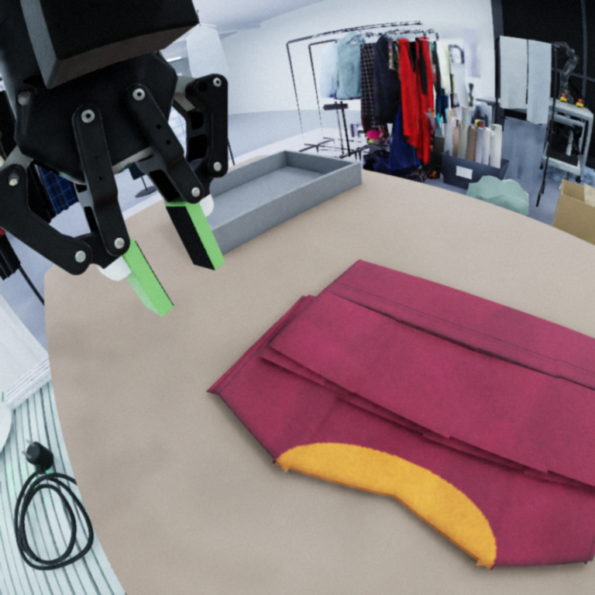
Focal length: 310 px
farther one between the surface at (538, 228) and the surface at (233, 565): The surface at (538, 228)
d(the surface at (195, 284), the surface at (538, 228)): 18.2 in
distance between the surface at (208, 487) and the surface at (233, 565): 2.2 in
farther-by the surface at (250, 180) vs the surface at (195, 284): 8.9 in
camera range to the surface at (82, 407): 9.2 in
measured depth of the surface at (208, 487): 6.9 in
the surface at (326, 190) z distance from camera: 17.7 in
